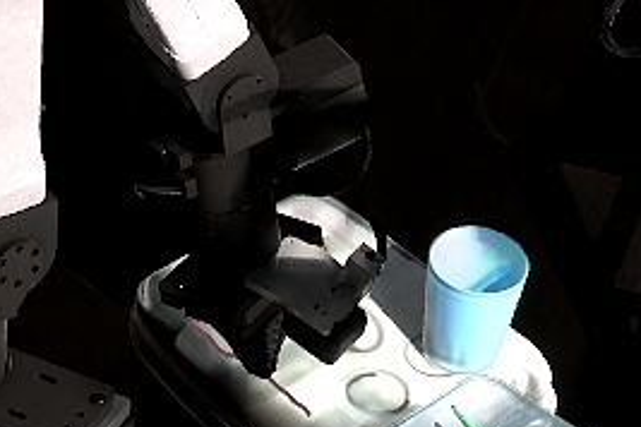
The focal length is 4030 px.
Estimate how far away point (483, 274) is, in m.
2.933
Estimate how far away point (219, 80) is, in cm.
249.8
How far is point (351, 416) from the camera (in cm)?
288.3
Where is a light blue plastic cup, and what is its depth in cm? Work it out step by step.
Position in the image: (457, 291)
Edges: (470, 374), (480, 228)
Span in the image = sqrt((480 - 470)^2 + (374 - 228)^2) = 146 px
Real span ≈ 10.6 cm
Distance from the camera = focal length * real span / span in the image = 4030 * 10.6 / 146 = 292.6 cm
